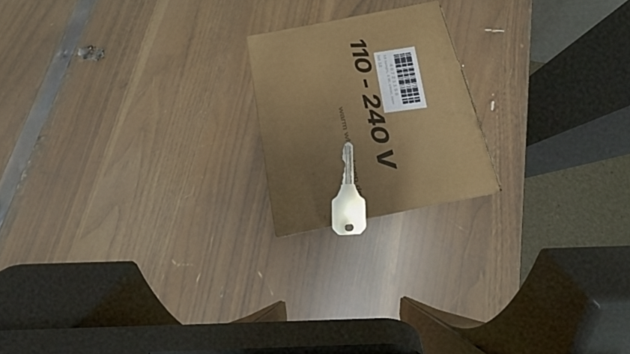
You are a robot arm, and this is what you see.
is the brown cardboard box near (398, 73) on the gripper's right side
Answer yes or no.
Yes

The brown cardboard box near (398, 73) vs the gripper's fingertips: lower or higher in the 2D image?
Higher

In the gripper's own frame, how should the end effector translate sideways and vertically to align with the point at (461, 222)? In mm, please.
Right 111 millimeters, down 56 millimeters

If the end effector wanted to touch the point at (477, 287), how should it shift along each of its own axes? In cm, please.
Right 12 centimeters, down 10 centimeters, forward 10 centimeters

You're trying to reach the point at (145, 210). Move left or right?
Left

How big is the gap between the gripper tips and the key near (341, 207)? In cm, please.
About 7 centimeters

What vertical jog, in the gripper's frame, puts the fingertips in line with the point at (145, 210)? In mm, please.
Down 45 millimeters

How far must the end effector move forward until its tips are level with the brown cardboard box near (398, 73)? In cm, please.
About 13 centimeters

